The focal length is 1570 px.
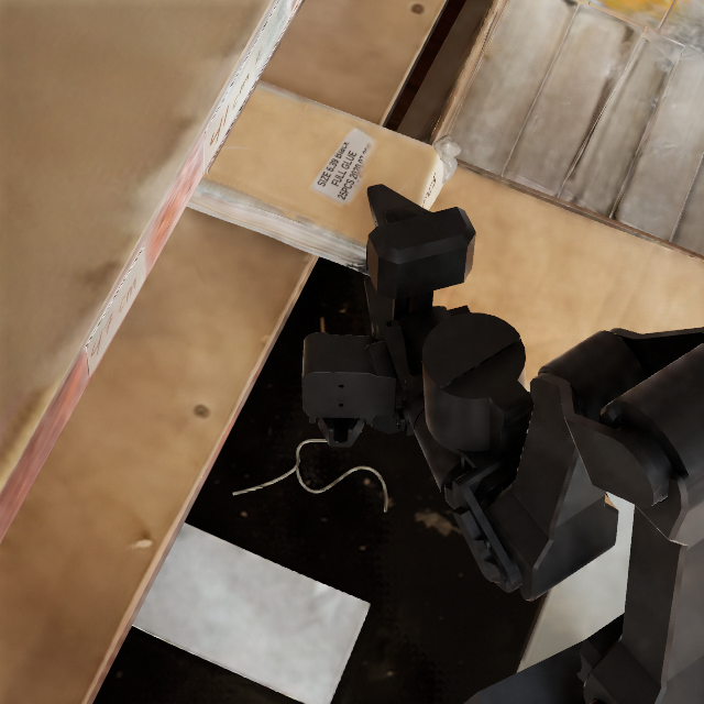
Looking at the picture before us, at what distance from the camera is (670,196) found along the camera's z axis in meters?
1.24

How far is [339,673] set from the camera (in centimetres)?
118.0

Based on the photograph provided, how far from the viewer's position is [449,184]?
1.14 metres

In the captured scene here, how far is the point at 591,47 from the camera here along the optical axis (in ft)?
4.21

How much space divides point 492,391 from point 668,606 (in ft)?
0.52

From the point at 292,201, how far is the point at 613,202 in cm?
33.3

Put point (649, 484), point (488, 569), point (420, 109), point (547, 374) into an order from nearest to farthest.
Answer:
1. point (649, 484)
2. point (547, 374)
3. point (488, 569)
4. point (420, 109)

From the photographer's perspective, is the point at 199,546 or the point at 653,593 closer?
the point at 653,593

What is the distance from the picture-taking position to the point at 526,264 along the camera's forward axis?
1.16m

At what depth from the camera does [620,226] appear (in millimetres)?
1128

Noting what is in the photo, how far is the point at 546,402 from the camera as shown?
74.2cm

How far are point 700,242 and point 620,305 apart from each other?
0.386 feet

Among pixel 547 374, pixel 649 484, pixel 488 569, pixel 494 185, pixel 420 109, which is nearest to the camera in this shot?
pixel 649 484

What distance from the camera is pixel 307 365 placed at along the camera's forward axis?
3.135 ft

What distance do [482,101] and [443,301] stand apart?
7.04 inches

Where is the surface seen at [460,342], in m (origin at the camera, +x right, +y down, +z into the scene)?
(0.060, -0.005, 0.867)

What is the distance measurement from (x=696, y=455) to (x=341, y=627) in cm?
59.8

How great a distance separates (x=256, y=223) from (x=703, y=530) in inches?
17.41

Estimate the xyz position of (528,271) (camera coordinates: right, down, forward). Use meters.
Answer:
(0.131, -0.060, 1.164)

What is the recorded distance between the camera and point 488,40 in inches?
50.29

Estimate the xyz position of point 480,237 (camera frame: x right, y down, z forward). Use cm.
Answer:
(9.4, -8.5, 115.8)

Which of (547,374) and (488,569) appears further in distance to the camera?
(488,569)
